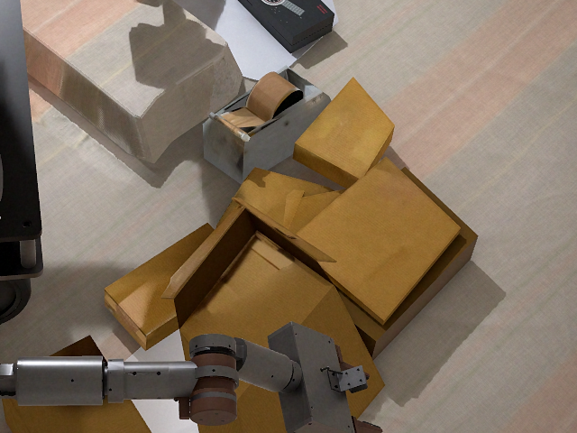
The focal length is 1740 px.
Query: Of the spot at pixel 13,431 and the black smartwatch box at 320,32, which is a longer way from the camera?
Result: The black smartwatch box at 320,32.
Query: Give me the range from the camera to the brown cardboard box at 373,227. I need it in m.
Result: About 2.66 metres.
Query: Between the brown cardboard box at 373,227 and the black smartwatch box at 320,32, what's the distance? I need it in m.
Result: About 0.45 metres.
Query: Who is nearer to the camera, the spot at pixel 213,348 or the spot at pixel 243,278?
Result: The spot at pixel 213,348.
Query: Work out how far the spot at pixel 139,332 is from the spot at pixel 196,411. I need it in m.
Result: About 0.55 metres.
